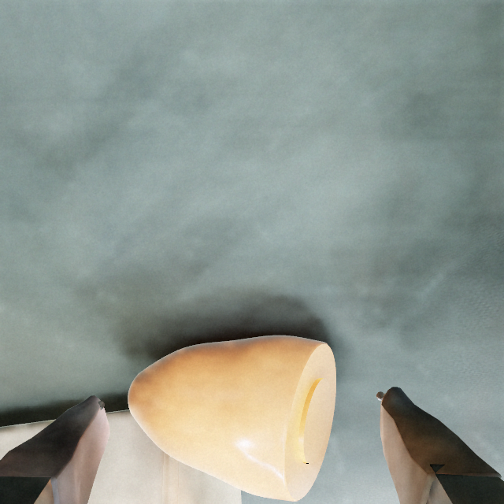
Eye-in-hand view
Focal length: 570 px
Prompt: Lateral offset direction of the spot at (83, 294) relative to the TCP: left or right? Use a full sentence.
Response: The spot at (83, 294) is positioned to the gripper's left.

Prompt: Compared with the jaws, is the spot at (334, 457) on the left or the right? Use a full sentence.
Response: In this image, the spot at (334, 457) sits on the gripper's right.

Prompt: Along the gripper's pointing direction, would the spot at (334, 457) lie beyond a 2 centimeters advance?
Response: yes

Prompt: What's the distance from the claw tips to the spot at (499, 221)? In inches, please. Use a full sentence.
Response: The gap between the jaw tips and the spot at (499, 221) is about 2.7 inches.

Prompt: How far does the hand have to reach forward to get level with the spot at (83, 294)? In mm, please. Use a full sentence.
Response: The approach depth from the fingertips to the spot at (83, 294) is about 7 millimeters.

